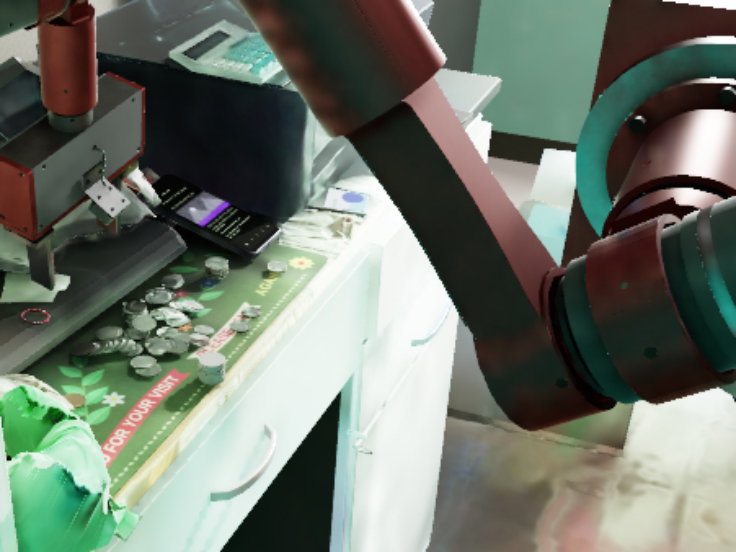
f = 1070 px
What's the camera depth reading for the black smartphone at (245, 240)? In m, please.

roughly 1.22 metres

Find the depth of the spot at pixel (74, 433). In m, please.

roughly 0.75 metres

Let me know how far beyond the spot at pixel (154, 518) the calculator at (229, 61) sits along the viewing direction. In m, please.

roughly 0.35 metres

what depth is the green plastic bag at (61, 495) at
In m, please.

roughly 0.72 metres

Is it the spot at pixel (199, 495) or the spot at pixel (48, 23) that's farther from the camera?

the spot at pixel (199, 495)

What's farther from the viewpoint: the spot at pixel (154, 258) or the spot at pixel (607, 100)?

the spot at pixel (154, 258)

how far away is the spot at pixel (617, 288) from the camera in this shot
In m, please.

roughly 0.55 metres

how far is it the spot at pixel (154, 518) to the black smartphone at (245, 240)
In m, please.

roughly 0.41 metres

